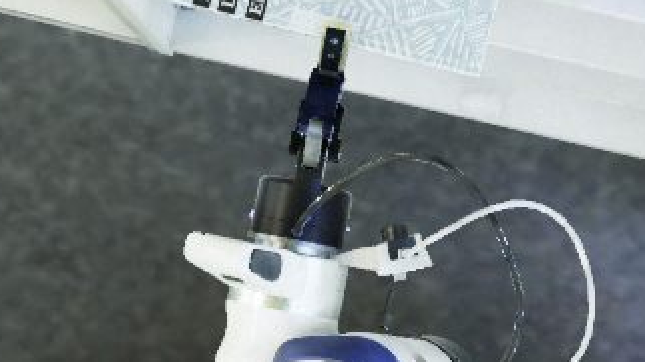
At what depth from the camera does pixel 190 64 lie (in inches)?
108.01

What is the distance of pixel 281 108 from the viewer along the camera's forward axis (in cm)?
274.1

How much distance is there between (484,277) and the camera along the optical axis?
8.970 ft

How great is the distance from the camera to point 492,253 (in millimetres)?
2735

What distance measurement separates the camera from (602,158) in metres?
2.738

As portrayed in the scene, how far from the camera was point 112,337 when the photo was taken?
273.3 cm

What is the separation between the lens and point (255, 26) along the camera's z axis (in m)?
2.662

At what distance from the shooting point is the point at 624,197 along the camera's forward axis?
2737 millimetres

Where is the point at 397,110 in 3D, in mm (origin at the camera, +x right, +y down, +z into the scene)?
(115, -108, 2741)

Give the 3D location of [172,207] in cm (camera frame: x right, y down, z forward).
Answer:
(-23.0, 4.1, 273.8)

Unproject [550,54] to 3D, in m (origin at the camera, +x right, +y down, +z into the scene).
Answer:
(0.247, -0.137, 1.938)

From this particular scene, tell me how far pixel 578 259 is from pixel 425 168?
0.273m

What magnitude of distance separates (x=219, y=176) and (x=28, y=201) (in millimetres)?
295

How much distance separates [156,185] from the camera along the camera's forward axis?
273.9cm

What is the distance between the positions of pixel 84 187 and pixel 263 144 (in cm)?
28.3

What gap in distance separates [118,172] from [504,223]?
0.597 metres
